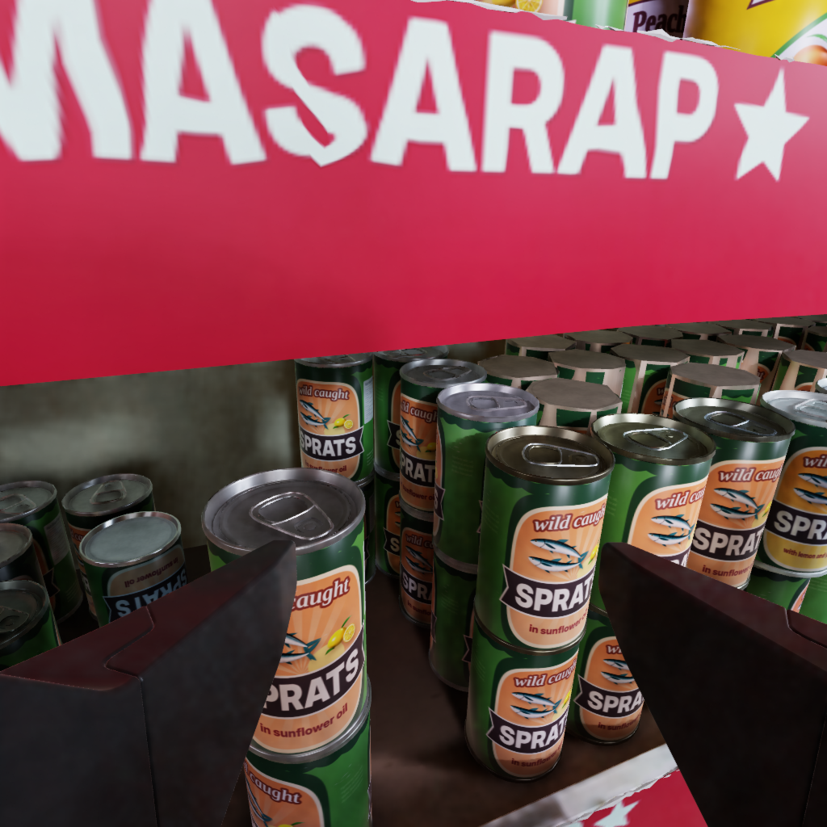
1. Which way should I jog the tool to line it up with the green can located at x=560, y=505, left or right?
right
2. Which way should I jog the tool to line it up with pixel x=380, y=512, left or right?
left
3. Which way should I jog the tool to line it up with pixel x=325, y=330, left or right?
left
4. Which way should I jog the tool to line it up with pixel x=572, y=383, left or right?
right
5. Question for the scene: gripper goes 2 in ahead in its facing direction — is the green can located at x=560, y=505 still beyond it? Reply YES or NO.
YES
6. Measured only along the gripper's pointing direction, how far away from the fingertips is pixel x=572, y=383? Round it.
~21 cm
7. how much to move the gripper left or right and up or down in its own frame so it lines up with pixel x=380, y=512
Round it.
left by 3 cm; down by 11 cm
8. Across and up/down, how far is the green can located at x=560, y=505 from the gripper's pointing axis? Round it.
right by 5 cm; down by 3 cm
